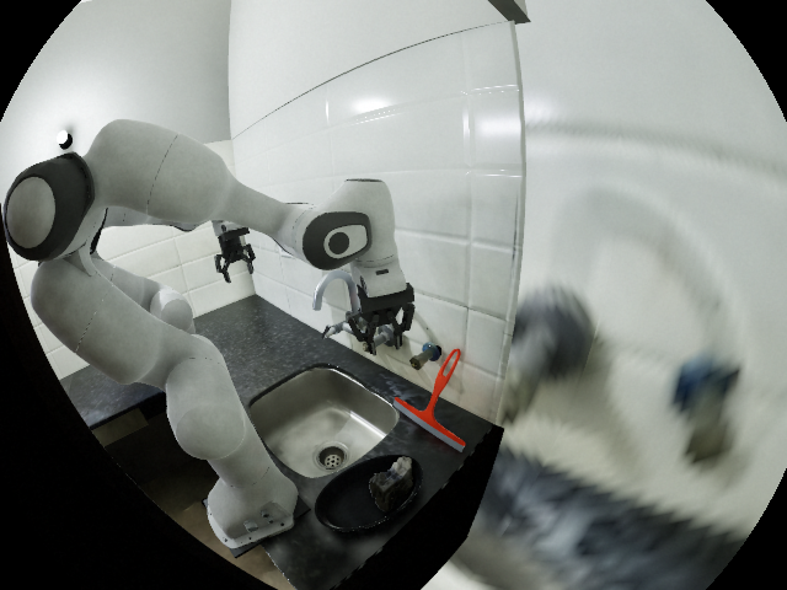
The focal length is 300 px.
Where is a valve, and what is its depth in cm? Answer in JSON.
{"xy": [422, 358], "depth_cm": 72.8}
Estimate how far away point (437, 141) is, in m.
0.555
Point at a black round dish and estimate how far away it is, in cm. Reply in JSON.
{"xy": [344, 508], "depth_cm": 49.8}
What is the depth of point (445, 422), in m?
0.717
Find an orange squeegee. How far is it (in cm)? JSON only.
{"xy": [444, 435], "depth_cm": 65.8}
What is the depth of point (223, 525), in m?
0.377
